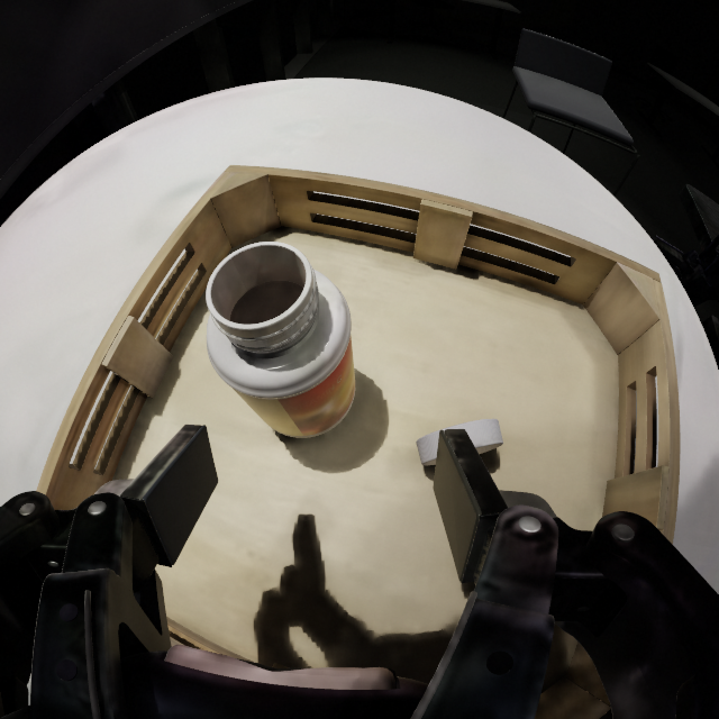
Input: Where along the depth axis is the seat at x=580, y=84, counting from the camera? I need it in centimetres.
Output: 93.2 cm
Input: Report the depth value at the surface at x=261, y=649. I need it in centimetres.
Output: 13.0 cm
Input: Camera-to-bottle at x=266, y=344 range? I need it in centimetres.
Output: 10.6 cm
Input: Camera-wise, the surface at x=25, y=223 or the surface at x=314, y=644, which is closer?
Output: the surface at x=314, y=644
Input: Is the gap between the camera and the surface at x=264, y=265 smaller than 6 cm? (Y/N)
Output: N
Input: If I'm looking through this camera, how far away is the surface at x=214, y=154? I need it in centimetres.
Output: 30.6 cm
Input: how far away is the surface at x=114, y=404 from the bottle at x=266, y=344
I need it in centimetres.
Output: 12.3 cm
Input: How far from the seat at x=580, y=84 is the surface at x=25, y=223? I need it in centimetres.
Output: 175.3 cm
